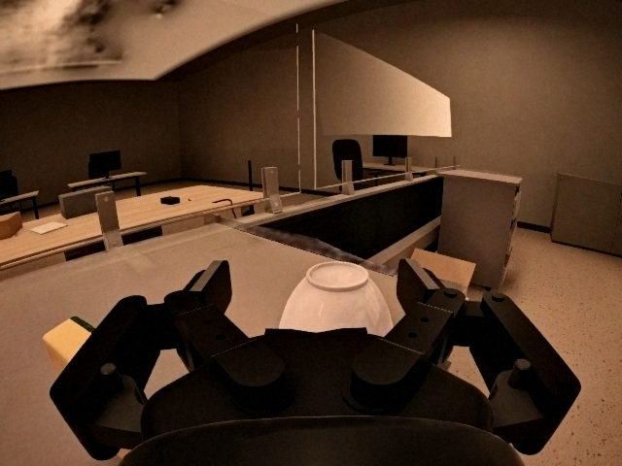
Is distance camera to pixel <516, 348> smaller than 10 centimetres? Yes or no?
yes

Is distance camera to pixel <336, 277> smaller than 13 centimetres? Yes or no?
no

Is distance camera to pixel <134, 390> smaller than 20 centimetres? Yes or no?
yes

